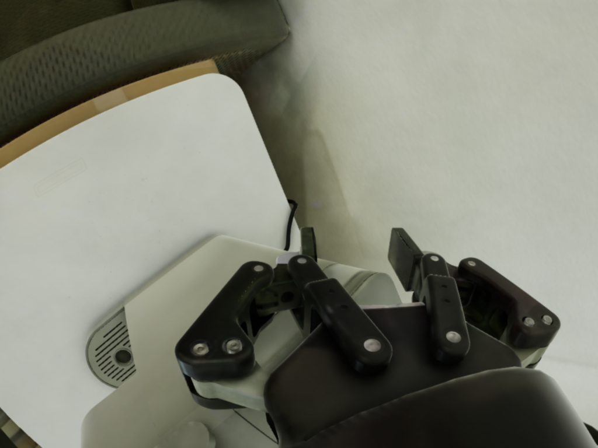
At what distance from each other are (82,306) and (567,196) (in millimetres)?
684

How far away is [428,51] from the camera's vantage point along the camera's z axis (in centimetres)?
35.4

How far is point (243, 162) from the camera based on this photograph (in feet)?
1.399

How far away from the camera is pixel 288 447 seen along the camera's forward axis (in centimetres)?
4.9

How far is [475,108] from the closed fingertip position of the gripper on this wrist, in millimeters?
338

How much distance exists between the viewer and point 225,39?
0.443 metres

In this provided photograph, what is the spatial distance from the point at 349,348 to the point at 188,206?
356mm

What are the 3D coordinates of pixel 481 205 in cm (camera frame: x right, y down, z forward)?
(30.2, -3.0, 41.3)

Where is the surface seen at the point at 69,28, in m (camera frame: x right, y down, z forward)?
(-0.507, -0.432, 0.388)

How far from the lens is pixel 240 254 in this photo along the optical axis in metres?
0.284

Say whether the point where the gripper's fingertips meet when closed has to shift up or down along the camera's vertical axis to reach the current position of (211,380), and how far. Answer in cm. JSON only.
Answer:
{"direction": "down", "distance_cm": 3.7}

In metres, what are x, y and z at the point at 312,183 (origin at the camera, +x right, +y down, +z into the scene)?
(0.035, -0.105, 0.742)

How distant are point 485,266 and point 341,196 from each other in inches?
22.51

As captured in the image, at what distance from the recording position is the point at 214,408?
0.079 meters

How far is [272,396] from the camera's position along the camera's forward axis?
0.065 meters

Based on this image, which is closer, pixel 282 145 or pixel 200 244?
pixel 200 244

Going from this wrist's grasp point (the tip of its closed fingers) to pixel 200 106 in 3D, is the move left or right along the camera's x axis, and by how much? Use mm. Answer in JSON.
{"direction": "left", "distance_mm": 175}

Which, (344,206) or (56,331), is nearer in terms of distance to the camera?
(56,331)

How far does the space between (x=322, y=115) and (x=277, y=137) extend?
7.71 inches

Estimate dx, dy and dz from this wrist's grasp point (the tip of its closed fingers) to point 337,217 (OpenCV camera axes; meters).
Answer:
(0.066, -0.026, 0.561)

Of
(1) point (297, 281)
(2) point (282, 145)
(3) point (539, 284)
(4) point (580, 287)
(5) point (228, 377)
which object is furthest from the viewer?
(2) point (282, 145)

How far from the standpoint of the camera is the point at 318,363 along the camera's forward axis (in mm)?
74

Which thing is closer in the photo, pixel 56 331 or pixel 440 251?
pixel 56 331

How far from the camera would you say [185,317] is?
218mm

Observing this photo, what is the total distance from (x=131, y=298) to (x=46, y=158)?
21.4 cm

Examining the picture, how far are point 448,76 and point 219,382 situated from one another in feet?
1.499

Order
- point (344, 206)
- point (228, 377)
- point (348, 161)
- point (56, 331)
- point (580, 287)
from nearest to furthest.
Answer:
point (228, 377), point (56, 331), point (580, 287), point (348, 161), point (344, 206)
